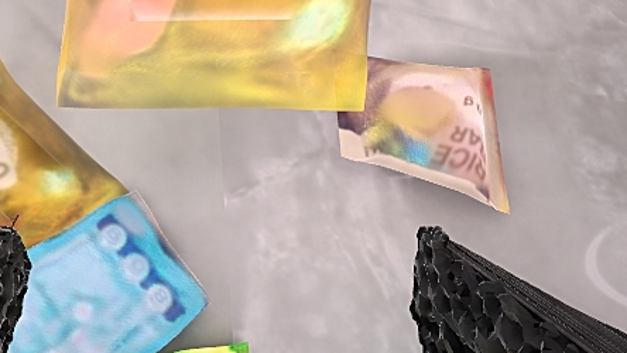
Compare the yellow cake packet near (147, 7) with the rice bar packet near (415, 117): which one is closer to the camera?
The yellow cake packet.

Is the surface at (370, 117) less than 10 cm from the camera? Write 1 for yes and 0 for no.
0

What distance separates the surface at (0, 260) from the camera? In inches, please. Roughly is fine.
3 in.

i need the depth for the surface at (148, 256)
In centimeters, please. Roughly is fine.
21 cm.

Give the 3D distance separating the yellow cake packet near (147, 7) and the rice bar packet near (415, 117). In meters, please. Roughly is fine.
0.17 m.

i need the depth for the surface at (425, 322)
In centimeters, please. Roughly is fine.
10 cm.

